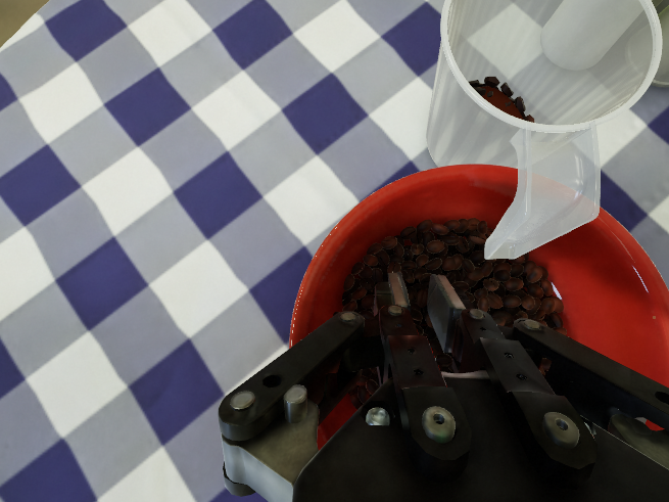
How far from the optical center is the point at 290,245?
20.3 cm

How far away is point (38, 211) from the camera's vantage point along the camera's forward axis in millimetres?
221

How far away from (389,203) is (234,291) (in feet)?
0.363

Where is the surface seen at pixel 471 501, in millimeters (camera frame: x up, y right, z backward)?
(-47, 26, -61)

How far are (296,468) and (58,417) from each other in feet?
0.655

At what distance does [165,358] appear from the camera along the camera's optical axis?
0.652ft

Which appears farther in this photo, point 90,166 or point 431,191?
point 90,166

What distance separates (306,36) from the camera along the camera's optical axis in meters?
0.226

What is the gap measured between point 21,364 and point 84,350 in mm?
37

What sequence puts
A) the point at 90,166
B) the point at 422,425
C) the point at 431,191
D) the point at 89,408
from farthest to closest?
1. the point at 90,166
2. the point at 89,408
3. the point at 431,191
4. the point at 422,425

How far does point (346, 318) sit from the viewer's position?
11.7 centimetres

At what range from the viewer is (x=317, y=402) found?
0.103m

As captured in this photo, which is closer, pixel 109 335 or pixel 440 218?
pixel 440 218

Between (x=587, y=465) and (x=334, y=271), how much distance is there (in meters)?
0.111

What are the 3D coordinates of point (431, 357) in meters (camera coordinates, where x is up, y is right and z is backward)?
(-0.030, 0.028, -0.091)

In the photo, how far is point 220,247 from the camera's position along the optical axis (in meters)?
0.207

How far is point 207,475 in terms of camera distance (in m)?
0.186

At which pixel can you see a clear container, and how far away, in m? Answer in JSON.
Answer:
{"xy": [508, 16], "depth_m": 0.155}
